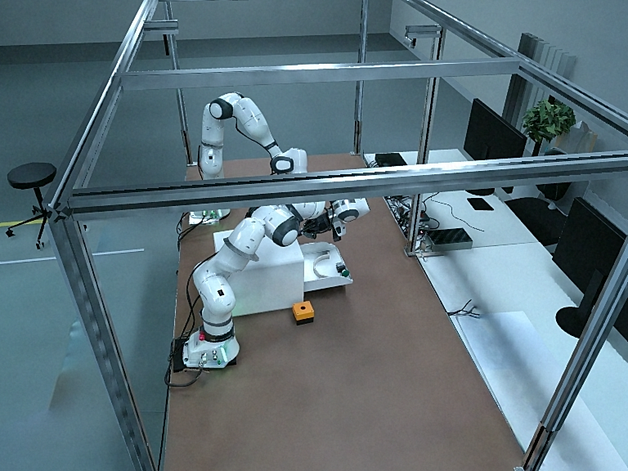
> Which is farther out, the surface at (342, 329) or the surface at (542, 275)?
the surface at (542, 275)
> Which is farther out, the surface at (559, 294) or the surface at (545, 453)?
the surface at (559, 294)
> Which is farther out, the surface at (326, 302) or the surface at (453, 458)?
the surface at (326, 302)
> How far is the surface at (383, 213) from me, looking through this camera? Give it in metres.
~2.93 m
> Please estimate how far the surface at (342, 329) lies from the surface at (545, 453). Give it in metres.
~0.90 m
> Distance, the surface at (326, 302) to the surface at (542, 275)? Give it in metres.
~1.11 m
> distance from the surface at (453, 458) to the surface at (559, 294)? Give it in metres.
~1.10 m
